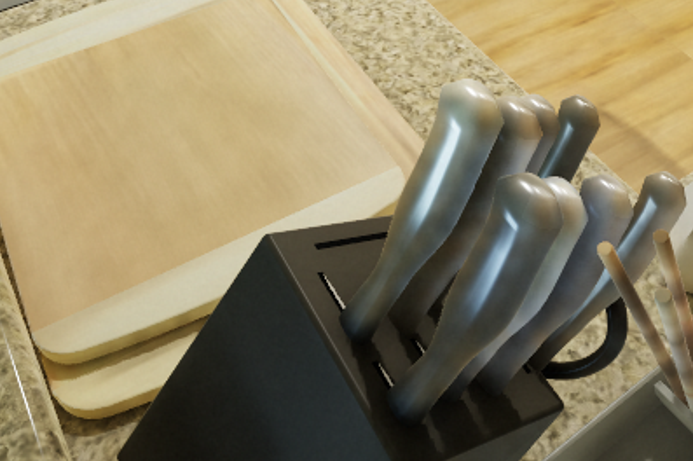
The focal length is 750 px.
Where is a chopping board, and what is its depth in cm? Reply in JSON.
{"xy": [116, 240], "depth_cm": 57.2}
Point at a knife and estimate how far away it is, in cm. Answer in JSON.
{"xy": [484, 288], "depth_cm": 26.0}
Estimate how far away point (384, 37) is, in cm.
78.3
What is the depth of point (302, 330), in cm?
33.8
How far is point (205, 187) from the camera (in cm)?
60.7
